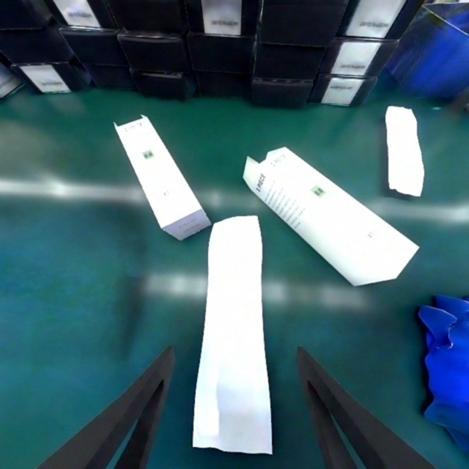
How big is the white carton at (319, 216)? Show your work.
Real size ≈ 18.1 cm
Opposite edges: (246, 161), (397, 274)
Size in the image = sqrt((397 - 246)^2 + (274 - 161)^2) = 189 px
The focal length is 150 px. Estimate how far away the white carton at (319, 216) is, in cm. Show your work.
Distance = focal length * real size / size in the image = 150 * 18.1 / 189 = 14.4 cm
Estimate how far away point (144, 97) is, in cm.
28.4
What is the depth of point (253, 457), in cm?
11.4
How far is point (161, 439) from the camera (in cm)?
11.8
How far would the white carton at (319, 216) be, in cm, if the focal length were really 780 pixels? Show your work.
Distance = focal length * real size / size in the image = 780 * 18.1 / 189 = 74.7 cm
